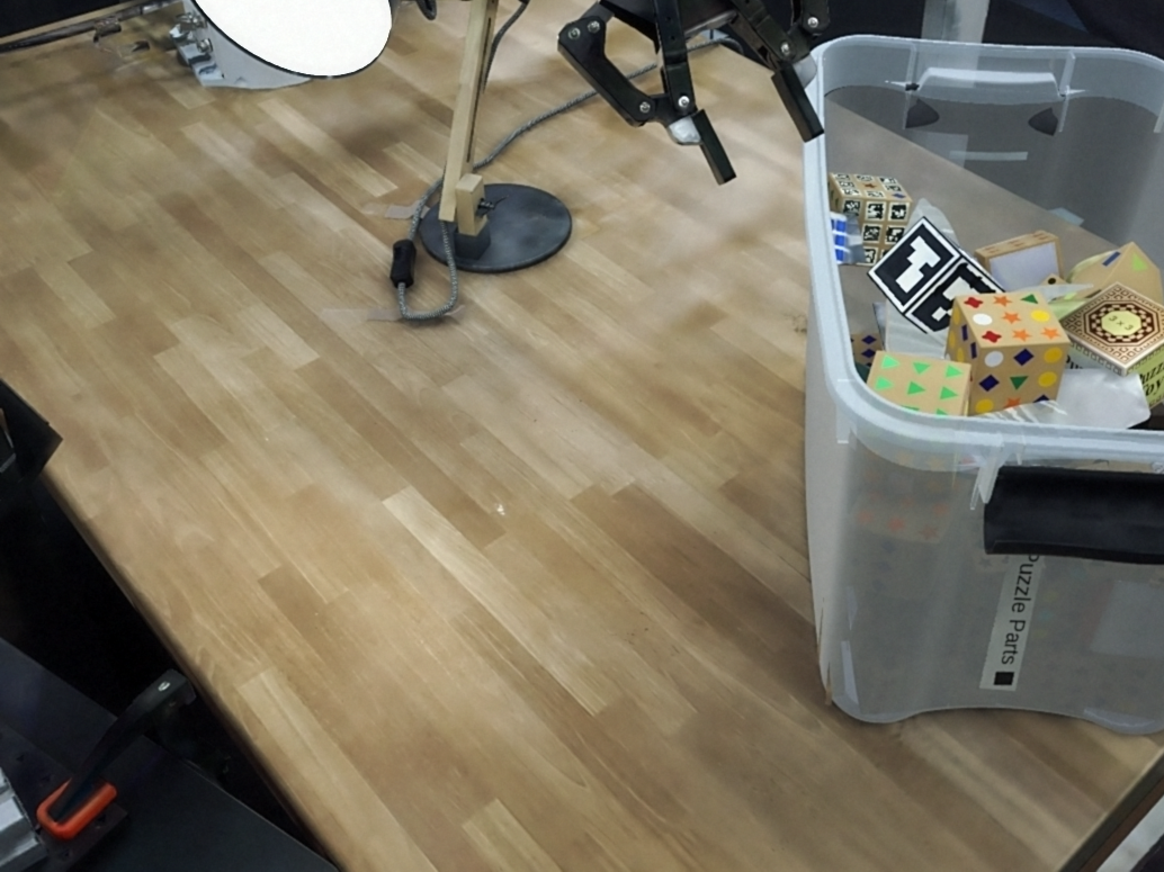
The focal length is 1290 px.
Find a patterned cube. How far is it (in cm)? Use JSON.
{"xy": [1029, 359], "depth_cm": 78.4}
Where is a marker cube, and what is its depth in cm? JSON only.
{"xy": [902, 278], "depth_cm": 87.7}
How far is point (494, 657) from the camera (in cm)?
89.0
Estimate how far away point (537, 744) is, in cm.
83.8
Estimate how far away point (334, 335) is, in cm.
115.6
